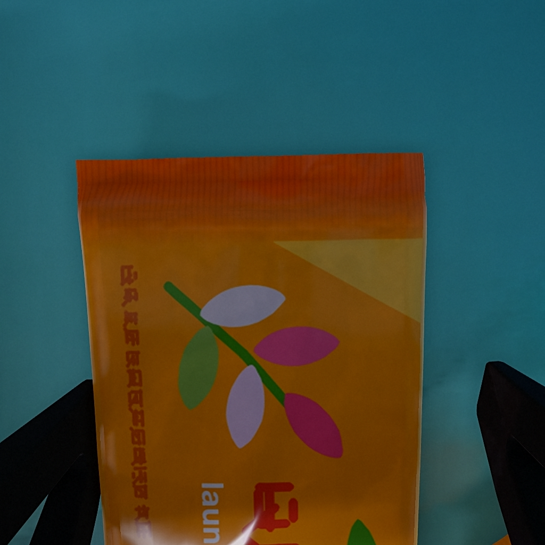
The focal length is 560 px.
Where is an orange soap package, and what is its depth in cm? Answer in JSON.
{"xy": [214, 368], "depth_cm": 10.3}
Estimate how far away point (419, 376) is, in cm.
10.4
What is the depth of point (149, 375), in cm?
10.3
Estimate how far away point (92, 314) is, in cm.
10.3
